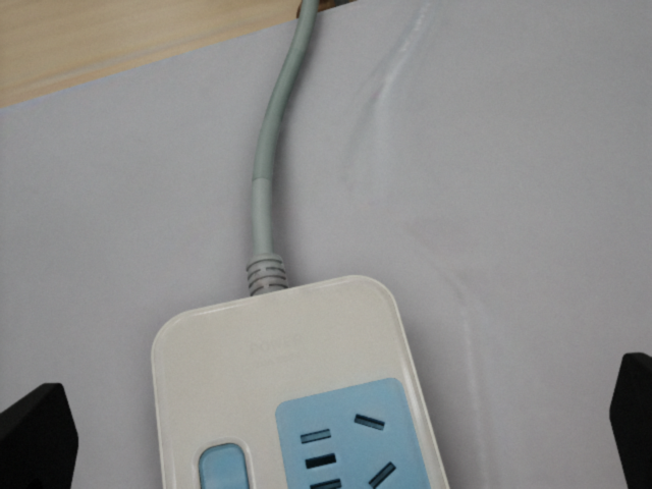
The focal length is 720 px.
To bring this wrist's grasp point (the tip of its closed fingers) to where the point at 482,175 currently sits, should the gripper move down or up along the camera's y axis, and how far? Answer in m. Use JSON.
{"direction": "up", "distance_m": 0.050}

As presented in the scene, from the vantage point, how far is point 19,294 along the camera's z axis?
0.809 feet

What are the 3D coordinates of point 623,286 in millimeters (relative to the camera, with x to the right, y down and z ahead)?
(97, 14, 234)

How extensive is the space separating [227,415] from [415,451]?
50mm

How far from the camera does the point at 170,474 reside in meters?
0.183

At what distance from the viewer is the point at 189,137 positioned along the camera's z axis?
27.6cm

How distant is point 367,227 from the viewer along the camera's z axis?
0.251 m

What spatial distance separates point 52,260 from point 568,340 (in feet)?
0.577

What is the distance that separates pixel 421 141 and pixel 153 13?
0.163 metres

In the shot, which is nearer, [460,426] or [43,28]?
[460,426]

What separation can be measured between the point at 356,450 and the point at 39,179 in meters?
0.164

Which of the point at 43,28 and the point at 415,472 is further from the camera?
the point at 43,28

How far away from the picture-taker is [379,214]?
253 millimetres

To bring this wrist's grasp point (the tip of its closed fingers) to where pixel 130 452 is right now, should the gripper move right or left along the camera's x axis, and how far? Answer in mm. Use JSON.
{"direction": "left", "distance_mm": 61}

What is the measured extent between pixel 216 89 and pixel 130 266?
0.271 ft

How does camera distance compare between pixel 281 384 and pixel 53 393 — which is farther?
pixel 281 384

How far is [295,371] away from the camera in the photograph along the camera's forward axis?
19.4 cm

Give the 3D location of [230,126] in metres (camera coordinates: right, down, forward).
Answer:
(-0.037, -0.045, 0.277)

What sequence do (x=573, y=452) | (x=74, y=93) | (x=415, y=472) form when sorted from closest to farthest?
(x=415, y=472) → (x=573, y=452) → (x=74, y=93)

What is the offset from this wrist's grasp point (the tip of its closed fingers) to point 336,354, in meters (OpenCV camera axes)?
(0.000, 0.005, 0.078)

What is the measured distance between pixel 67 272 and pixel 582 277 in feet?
0.571

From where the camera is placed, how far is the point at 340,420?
18.7cm

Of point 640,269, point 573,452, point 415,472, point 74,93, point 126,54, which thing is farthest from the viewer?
point 126,54

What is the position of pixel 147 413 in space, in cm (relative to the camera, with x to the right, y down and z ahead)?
(-5.5, 5.2, 22.3)

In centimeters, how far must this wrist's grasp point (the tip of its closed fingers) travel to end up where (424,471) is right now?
7.2

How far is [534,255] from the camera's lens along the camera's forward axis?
0.793 feet

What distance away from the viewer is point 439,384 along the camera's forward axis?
222 mm
